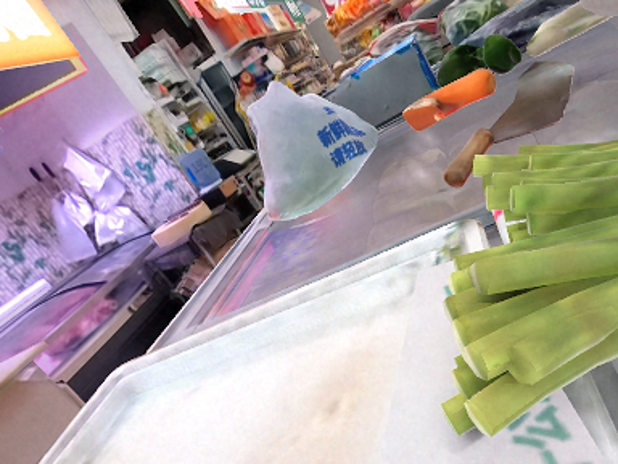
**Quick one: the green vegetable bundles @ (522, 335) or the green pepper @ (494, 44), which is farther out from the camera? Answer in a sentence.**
Comparing the green vegetable bundles @ (522, 335) and the green pepper @ (494, 44), the more distant object is the green pepper.

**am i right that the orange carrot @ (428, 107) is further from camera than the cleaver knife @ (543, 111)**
Yes.

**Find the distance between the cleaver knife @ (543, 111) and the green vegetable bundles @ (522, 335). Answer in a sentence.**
As the crow flies, the cleaver knife @ (543, 111) to the green vegetable bundles @ (522, 335) is 52.2 cm.

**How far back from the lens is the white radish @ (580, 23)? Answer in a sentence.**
The estimated depth of the white radish @ (580, 23) from the camera is 82.1 cm.

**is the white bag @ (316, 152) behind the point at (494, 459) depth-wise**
Yes.

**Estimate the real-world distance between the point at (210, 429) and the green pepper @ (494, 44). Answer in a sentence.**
The vector from the point at (210, 429) to the green pepper @ (494, 44) has a length of 86.2 cm.

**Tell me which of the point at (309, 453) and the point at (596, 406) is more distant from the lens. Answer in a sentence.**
Between the point at (596, 406) and the point at (309, 453), the one that lies farther from the camera is the point at (309, 453).

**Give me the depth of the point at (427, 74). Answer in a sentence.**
The camera is separated from the point at (427, 74) by 114.1 cm.

